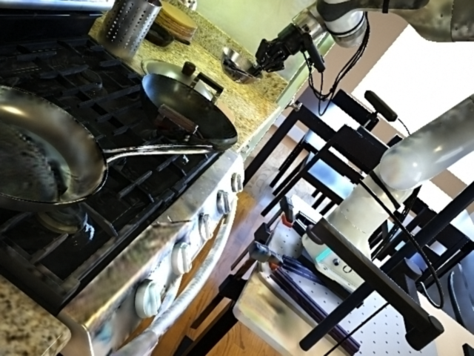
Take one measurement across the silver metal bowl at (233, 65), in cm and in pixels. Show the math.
True span ≈ 11.3 cm
Opposite edges: (221, 55), (255, 81)
Span in the image = √((255 − 221)² + (81 − 55)²) = 43 px
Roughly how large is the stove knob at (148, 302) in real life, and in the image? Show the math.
True span ≈ 5.6 cm
Opposite edges: (148, 278), (148, 317)
Span in the image = 317 − 278 = 39 px
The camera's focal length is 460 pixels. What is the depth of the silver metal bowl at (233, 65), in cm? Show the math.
Distance = focal length × true span / span in the image = 460 × 11.3 / 43 = 120.9 cm
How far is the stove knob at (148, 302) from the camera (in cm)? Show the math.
Distance = focal length × true span / span in the image = 460 × 5.6 / 39 = 66.1 cm
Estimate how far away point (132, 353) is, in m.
0.683
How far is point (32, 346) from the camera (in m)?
0.527
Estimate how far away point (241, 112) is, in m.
1.597
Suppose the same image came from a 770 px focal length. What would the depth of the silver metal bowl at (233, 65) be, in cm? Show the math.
Distance = focal length × true span / span in the image = 770 × 11.3 / 43 = 202.3 cm
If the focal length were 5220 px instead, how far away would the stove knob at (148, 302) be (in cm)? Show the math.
Distance = focal length × true span / span in the image = 5220 × 5.6 / 39 = 749.5 cm
